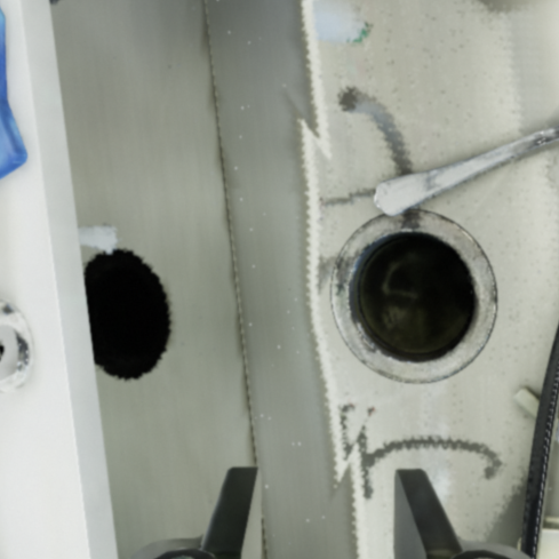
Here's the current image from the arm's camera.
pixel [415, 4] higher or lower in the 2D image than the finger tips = higher
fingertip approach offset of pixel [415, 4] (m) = 0.284
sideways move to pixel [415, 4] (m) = right 0.065
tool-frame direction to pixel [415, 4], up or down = up
